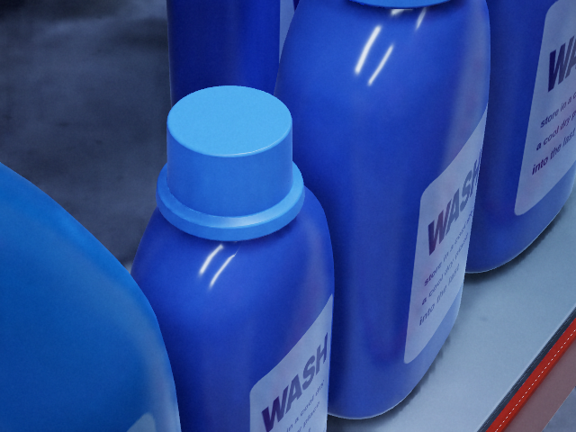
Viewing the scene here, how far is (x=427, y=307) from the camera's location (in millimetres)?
433

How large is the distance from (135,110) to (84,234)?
339 millimetres

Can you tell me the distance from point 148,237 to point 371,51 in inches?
3.24

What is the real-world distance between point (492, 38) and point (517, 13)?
1.2 centimetres

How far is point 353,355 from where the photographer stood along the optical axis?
1.390 feet

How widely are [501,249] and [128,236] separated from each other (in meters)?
0.149

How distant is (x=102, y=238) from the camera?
0.525 meters

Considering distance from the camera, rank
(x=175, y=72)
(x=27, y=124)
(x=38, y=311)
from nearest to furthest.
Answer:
(x=38, y=311), (x=175, y=72), (x=27, y=124)

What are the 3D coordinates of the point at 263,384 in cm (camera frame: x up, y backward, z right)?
(-4.7, -36.0, -0.7)

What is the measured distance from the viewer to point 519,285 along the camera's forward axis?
1.665ft

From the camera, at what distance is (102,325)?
25.6 cm

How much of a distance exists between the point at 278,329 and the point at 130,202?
202mm

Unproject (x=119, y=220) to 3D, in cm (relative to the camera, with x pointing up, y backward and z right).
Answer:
(-0.2, -53.5, -6.9)

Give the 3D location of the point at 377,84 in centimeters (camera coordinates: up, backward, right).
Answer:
(3.7, -36.8, 2.5)

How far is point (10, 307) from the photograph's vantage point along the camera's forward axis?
23.2cm

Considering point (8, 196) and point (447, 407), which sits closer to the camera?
point (8, 196)

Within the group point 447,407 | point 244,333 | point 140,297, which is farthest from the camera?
point 447,407

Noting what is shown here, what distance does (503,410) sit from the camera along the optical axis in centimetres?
45.1

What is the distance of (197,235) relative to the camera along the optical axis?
0.338m

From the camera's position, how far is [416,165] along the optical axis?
0.384 m

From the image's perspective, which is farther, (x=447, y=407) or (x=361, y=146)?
(x=447, y=407)

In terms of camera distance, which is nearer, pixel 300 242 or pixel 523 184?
pixel 300 242

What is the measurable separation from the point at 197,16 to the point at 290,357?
0.167 meters
